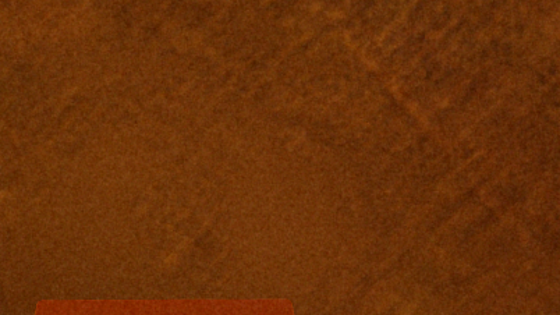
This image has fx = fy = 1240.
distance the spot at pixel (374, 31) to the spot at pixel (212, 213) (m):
0.044
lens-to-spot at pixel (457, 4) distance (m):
0.198
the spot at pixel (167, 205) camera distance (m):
0.217
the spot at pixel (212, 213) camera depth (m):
0.218
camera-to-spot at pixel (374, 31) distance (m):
0.200
